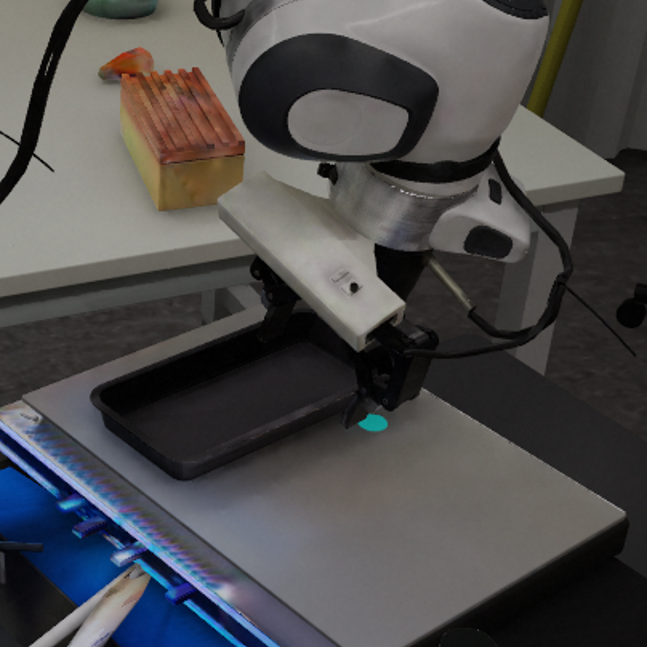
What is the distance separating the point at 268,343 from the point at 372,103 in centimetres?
42.1

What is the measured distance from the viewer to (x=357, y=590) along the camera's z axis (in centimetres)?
103.8

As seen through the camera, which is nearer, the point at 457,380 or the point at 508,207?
the point at 508,207

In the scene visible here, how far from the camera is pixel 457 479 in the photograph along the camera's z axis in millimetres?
1159

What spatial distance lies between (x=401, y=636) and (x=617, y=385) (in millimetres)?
2097

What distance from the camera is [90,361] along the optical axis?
2932mm

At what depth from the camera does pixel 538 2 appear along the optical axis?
2.976 feet

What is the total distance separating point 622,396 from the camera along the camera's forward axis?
3.001 m

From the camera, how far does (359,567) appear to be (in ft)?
3.473

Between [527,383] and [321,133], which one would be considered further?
[527,383]

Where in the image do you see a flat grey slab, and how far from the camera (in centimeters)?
[316, 506], 111.3 centimeters

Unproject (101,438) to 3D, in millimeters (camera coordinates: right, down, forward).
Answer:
(-165, 85, 1159)

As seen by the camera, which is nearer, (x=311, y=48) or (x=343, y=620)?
(x=311, y=48)

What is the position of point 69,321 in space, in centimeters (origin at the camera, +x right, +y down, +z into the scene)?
(-49.6, -0.6, 305.3)

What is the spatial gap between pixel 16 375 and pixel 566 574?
1.907 m

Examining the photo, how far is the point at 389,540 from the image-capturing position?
108.8 cm

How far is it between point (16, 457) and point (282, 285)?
24.9 centimetres

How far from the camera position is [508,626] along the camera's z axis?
1079 mm

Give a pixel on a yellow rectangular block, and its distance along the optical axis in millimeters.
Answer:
[191, 180], 1733 millimeters
